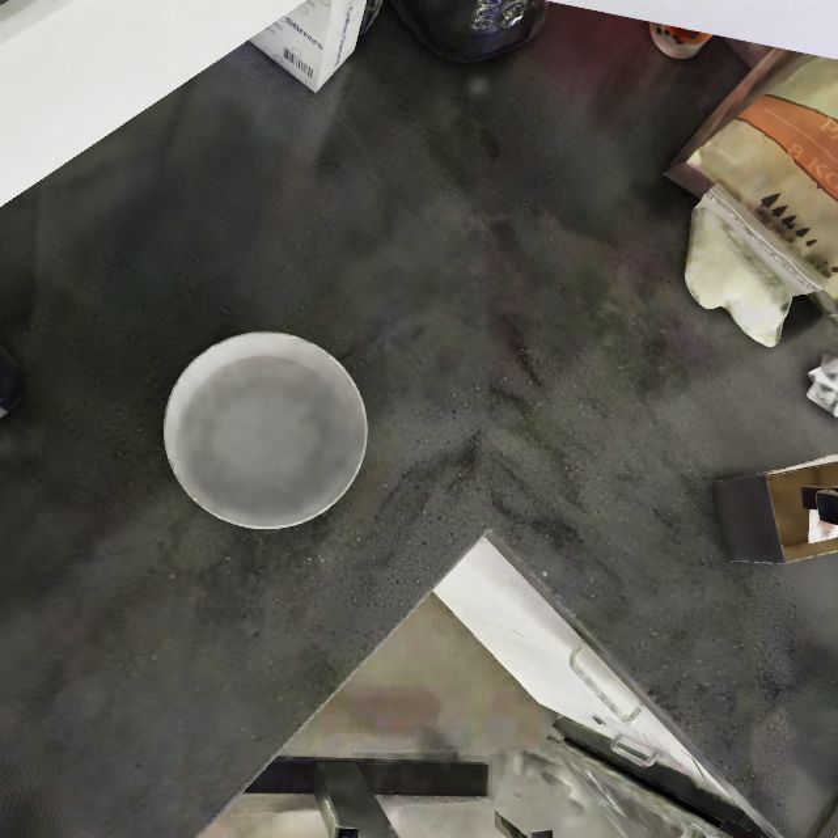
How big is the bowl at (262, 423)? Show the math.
Real size: about 17.2 cm
Opposite edges: (163, 430), (367, 430)
Size in the image = 367 - 163 = 204 px
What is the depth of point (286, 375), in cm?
71.6
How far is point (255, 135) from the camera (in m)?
0.763
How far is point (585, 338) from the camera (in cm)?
81.1
